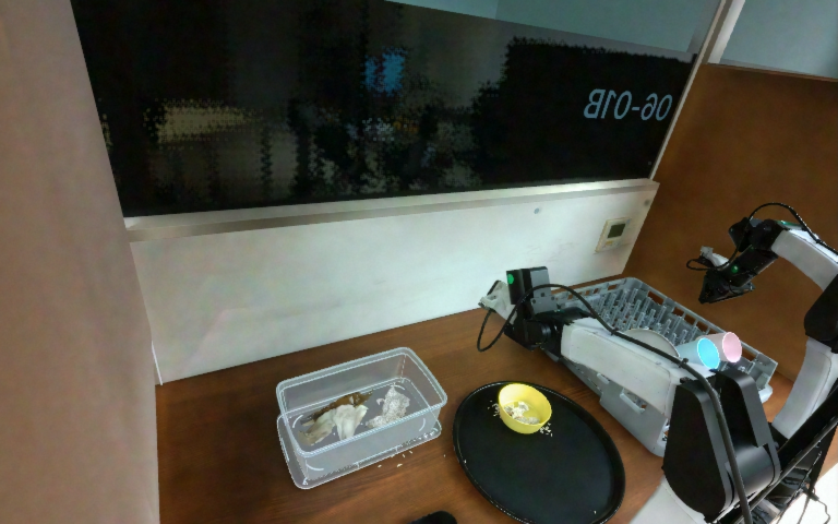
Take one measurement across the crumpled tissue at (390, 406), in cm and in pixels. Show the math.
Real span ~ 10.7 cm
Opposite edges: (369, 426), (403, 395)
Apparent span = sqrt((403 - 369)**2 + (426 - 395)**2) = 46 px
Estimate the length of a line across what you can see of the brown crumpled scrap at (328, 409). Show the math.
Real span ~ 15.6 cm
Opposite edges: (300, 420), (371, 393)
Apparent span = sqrt((371 - 300)**2 + (420 - 393)**2) = 76 px
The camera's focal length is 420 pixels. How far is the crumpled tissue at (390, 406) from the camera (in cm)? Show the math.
Distance = focal length * real span / apparent span = 420 * 10.7 / 46 = 97.7 cm
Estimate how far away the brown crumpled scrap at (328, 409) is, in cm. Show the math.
Distance = focal length * real span / apparent span = 420 * 15.6 / 76 = 86.2 cm
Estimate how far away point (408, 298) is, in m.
1.181
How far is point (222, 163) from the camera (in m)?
0.819
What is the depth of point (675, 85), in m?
1.372
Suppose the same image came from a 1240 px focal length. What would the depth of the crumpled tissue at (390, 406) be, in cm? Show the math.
Distance = focal length * real span / apparent span = 1240 * 10.7 / 46 = 288.4 cm
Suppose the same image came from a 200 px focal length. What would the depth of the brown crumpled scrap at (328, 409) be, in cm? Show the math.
Distance = focal length * real span / apparent span = 200 * 15.6 / 76 = 41.1 cm
